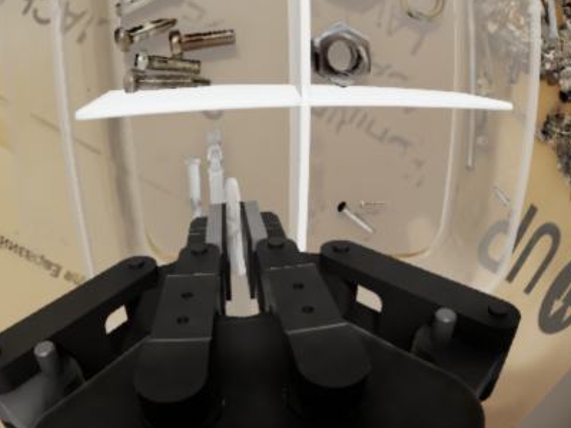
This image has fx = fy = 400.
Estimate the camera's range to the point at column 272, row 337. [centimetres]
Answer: Close to 8.1 cm.
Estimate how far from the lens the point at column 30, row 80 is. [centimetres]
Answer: Roughly 15.8 cm.
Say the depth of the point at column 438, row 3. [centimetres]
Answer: 17.1 cm or so.
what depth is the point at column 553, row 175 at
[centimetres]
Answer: Its depth is about 23.3 cm.
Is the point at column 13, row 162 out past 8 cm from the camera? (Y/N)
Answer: Y
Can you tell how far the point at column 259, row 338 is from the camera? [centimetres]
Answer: That's 8.1 cm.
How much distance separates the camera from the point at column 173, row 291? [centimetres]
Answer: Its depth is about 8.6 cm.
